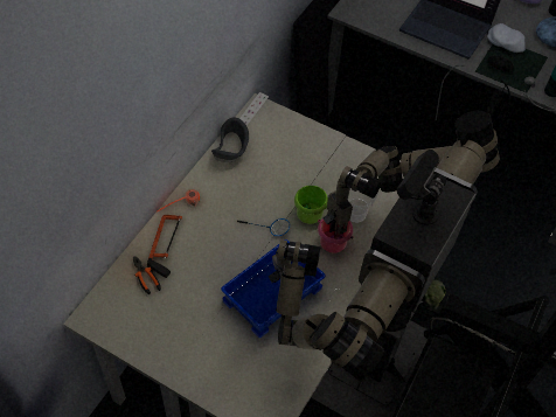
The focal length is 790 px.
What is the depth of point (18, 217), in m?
2.106
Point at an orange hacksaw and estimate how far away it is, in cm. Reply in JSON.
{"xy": [158, 269], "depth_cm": 269.1}
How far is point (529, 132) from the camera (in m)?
4.015
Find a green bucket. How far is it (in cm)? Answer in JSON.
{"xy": [317, 200], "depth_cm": 283.1}
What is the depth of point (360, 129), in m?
4.033
